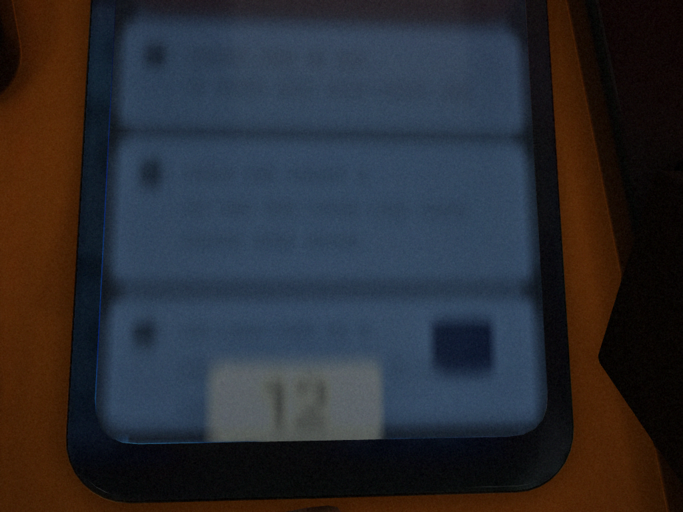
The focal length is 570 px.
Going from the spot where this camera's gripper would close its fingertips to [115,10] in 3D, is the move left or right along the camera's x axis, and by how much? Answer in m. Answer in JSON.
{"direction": "left", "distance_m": 0.029}

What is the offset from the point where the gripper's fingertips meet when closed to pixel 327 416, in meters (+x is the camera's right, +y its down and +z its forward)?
(0.003, 0.020, 0.010)

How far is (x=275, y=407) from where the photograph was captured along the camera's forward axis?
78 mm

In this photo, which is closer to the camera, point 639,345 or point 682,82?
point 639,345

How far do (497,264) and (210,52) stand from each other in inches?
2.06

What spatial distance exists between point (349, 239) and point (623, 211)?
0.042 m

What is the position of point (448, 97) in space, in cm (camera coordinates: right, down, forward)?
(1.6, -2.4, 8.6)

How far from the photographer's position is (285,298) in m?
0.080

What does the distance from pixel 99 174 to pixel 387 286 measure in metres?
0.044

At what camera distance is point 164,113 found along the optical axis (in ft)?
0.270

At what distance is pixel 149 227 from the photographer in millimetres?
80

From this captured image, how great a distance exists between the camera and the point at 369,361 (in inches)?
3.12

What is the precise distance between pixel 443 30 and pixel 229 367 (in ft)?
0.194

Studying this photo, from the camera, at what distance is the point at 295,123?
3.29 inches

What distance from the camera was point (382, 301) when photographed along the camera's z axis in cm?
8.1

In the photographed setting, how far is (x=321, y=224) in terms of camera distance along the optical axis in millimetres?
82

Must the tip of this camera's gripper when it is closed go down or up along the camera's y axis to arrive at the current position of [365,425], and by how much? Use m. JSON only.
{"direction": "down", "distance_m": 0.021}

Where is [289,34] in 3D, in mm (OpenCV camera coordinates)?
(-8, -33, 85)

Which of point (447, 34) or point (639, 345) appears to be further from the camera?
point (447, 34)

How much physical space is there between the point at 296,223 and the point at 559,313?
40mm

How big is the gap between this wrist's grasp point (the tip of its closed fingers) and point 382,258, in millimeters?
18

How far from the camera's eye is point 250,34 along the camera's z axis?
0.278 feet

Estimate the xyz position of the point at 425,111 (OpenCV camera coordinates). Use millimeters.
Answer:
(12, -22, 85)

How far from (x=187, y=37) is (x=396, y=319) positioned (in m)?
0.051
